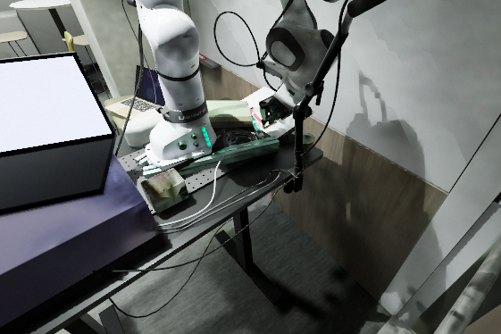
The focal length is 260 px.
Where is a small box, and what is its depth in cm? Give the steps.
Pixel: (164, 197)
Edge pixels: (158, 174), (173, 205)
Size in pixels = √((173 − 158)² + (205 − 174)²) = 34 px
True size ≈ 9.4 cm
Distance from the camera = focal length × true size ÷ size in pixels = 260 × 9.4 ÷ 34 = 71.9 cm
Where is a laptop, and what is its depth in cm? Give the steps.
Pixel: (28, 105)
Edge pixels: (8, 58), (24, 209)
Size in pixels = √((24 − 8)² + (209 − 58)²) = 152 px
True size ≈ 33.4 cm
Distance from the camera = focal length × true size ÷ size in pixels = 260 × 33.4 ÷ 152 = 57.1 cm
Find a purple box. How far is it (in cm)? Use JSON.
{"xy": [59, 251], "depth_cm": 48.5}
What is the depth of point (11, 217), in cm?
52.9
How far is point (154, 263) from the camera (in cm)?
58.7
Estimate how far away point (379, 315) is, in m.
1.407
